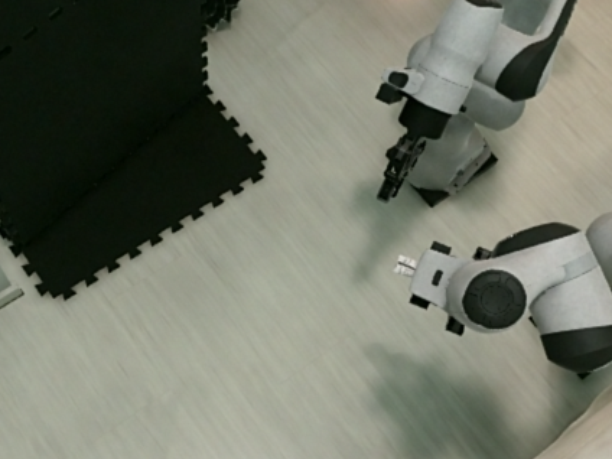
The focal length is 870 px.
Find the distance between point (9,387) and the camera. Roughly is fine. Spell it out.
one hundred seventy-six centimetres
What's the 3D distance point (9,387) to the foam mat at (153,202)? Roughly is fine. Spell it out.
fifty-one centimetres
please estimate depth for the foam mat at (153,202)
Roughly is fine. Spell it out.
one hundred ninety-six centimetres
what is the distance from camera to point (244,12) minus the distance to point (201,422)
Roughly is fine. Spell it out.
forty-five centimetres
does point (321,65) sit further than 400 centimetres away from the lens
Answer yes or no.
no
how far away is point (449,124) from the camera in this shot
Roughly is fine. Spell it out.
one hundred eighty-two centimetres
How far into the scene is point (609,20), counting from the camera? Roughly is fine. Spell it out.
two hundred thirty-one centimetres
